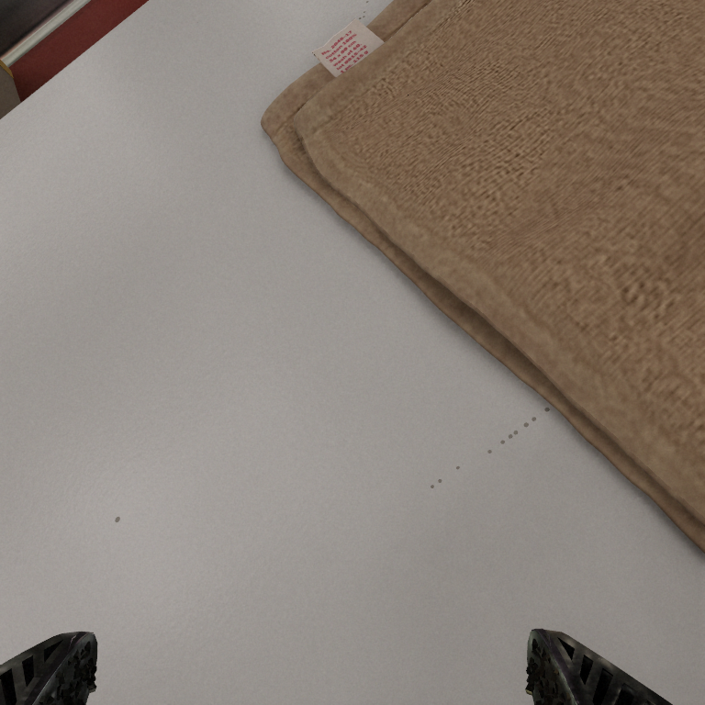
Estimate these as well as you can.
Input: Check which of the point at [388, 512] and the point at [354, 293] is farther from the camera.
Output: I'd go with the point at [354, 293].
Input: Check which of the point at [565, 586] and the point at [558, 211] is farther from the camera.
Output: I'd go with the point at [558, 211].
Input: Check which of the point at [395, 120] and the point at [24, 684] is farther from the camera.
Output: I'd go with the point at [395, 120].
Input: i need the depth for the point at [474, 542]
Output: The depth is 22.9 centimetres.
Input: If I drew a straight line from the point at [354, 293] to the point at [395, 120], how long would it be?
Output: About 7.9 centimetres apart.
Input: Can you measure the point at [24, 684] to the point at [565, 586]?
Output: I get 15.2 centimetres.
